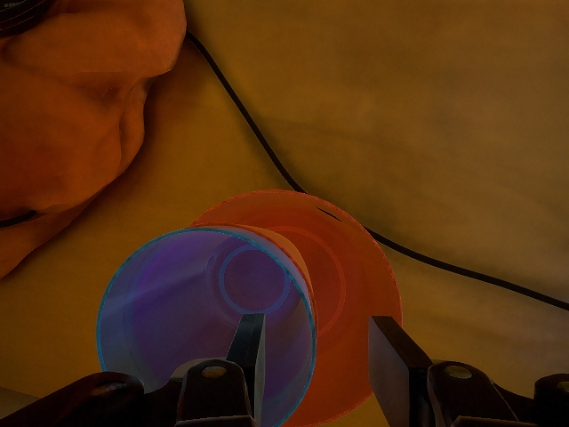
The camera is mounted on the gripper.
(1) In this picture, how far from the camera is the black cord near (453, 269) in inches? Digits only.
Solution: 7
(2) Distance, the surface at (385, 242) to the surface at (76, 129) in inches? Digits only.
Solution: 7
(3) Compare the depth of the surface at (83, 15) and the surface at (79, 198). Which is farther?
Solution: surface at (79, 198)
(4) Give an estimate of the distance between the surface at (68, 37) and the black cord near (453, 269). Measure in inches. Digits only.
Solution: 8
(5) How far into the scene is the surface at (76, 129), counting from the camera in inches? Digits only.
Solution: 7
